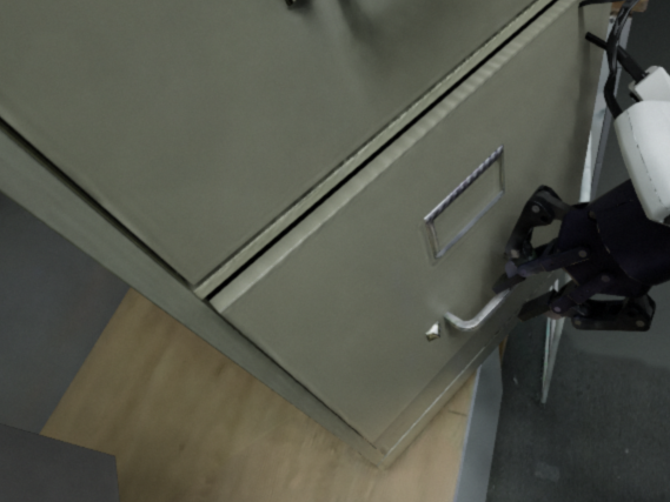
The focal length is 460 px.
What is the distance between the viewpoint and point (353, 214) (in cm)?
26.6

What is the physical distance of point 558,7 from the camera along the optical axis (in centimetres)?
29.6

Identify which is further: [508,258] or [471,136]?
[508,258]

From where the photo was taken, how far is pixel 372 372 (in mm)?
385

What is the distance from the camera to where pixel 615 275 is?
1.026ft

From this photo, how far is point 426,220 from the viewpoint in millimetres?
315

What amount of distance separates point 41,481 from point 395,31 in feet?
0.928

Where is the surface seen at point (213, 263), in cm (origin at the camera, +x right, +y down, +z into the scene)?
(-5.6, 0.7, 23.6)

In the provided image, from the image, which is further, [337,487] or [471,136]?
[337,487]

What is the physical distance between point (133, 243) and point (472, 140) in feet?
0.696

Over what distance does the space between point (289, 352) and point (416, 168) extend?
139 mm

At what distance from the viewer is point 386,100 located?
250 mm

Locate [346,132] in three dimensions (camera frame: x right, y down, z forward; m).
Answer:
(0.009, -0.061, 0.245)

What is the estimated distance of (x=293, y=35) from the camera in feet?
0.656

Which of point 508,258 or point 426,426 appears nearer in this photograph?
point 508,258

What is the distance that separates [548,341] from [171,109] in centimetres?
149.6

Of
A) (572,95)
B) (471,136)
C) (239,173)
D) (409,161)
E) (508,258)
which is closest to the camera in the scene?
(239,173)

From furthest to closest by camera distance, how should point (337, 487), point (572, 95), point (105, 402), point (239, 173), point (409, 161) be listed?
point (105, 402) > point (337, 487) > point (572, 95) > point (409, 161) > point (239, 173)

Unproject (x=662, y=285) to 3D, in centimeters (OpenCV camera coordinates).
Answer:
(110.1, 11.4, 140.9)

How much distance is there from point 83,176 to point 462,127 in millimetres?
208

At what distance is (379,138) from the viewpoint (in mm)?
263

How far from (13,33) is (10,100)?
0.76 inches

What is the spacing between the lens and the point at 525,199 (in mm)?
404
